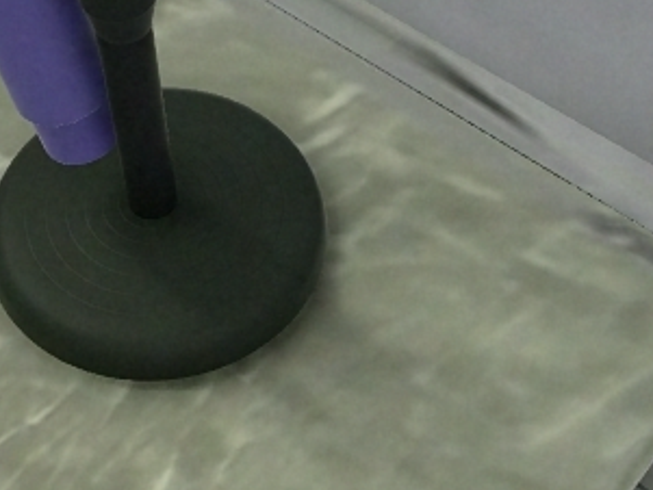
the black microphone stand at (146, 265) z distance from camera: 44cm.
camera depth of the surface at (191, 109): 48cm.
the black microphone stand at (146, 265) distance from the surface at (48, 432): 6cm.
depth to the surface at (50, 176): 46cm.
depth of the surface at (369, 241): 47cm.
sensor-to-surface at (445, 482) distance: 42cm.
sensor-to-surface at (487, 291) distance: 46cm.
